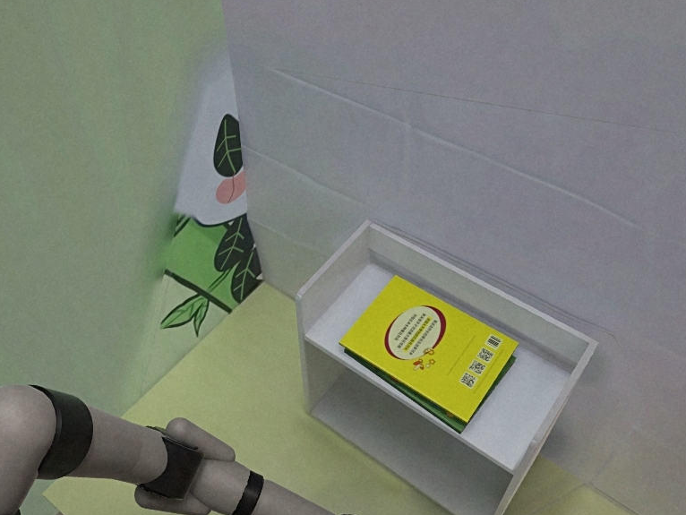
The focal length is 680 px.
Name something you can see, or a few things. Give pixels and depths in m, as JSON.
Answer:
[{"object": "yellow book", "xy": [414, 344], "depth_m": 1.052}, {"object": "white bookshelf", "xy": [474, 462], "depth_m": 1.247}]

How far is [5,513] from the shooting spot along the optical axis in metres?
0.62

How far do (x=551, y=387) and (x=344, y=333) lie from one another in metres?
0.33

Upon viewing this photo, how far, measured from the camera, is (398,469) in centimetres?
123.7

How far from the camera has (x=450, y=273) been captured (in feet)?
3.47

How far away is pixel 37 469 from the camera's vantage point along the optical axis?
2.078 feet

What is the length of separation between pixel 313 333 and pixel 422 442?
0.34 meters

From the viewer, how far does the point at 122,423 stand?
77.1 cm

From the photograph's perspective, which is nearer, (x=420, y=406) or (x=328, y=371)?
(x=420, y=406)

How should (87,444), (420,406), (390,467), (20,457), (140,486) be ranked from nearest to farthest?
(20,457), (87,444), (140,486), (420,406), (390,467)

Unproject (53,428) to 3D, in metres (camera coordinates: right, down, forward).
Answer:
(-0.275, 0.163, 0.635)

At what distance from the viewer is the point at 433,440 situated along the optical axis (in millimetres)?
1273

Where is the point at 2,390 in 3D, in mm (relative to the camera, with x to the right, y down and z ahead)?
(-319, 126, 624)

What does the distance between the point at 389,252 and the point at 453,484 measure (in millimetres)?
441

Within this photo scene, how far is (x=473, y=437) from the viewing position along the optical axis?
3.243 ft

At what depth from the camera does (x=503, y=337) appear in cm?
106.0

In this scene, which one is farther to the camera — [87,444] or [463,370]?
[463,370]

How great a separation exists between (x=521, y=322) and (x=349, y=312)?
0.27 metres
